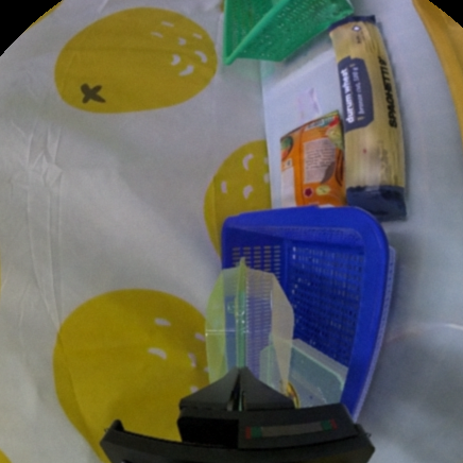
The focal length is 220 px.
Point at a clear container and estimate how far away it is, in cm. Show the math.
Location: (263, 341)
Endpoints: (206, 319), (293, 328)
Size in pixels = sqrt((293 - 206)^2 + (328 - 319)^2) = 87 px
Actual size ≈ 6.6 cm
Distance = focal length * actual size / size in pixels = 220 * 6.6 / 87 = 16.7 cm
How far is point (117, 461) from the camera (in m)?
0.051
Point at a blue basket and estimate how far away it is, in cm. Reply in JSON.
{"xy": [366, 233], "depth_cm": 12.7}
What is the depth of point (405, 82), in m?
0.138
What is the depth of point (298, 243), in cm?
34.1
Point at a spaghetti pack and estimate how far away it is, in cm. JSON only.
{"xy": [366, 183], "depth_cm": 18.2}
